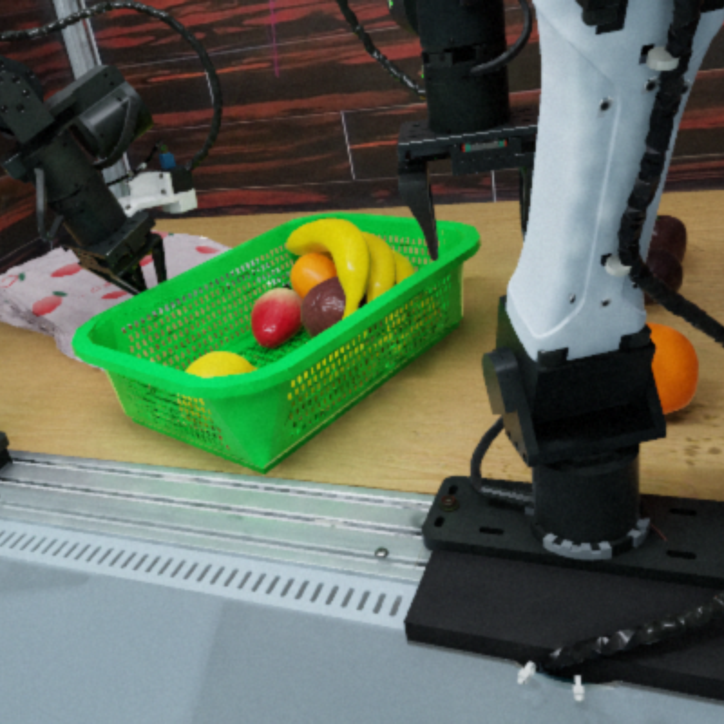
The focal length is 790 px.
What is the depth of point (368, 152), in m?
1.268
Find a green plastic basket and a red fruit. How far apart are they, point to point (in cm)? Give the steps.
Green plastic basket: at (238, 415), depth ~ 62.1 cm
Red fruit: at (281, 308), depth ~ 84.5 cm
Offset in the image plane ~ 10.2 cm
Depth offset = 84.5 - 62.1 = 22.4 cm
Distance = sqrt(offset in the image plane**2 + depth offset**2) = sqrt(10.2**2 + 22.4**2) = 24.6 cm
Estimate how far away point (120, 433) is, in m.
0.763
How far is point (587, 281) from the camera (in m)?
0.386
